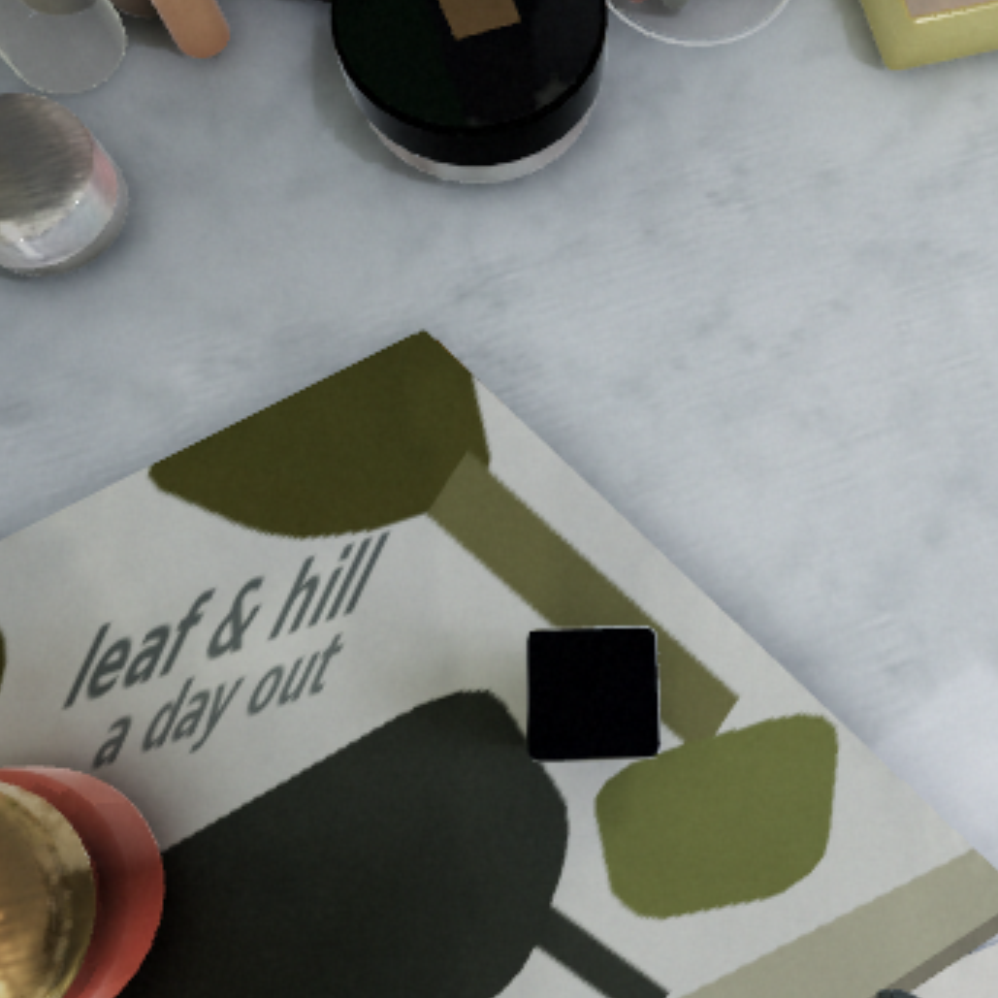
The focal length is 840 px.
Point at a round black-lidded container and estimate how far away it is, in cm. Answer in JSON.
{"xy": [440, 33], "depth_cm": 23.8}
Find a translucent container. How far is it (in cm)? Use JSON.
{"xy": [59, 7], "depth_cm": 23.5}
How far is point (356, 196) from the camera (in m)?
0.257
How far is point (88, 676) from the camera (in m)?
0.202
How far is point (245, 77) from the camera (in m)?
0.263
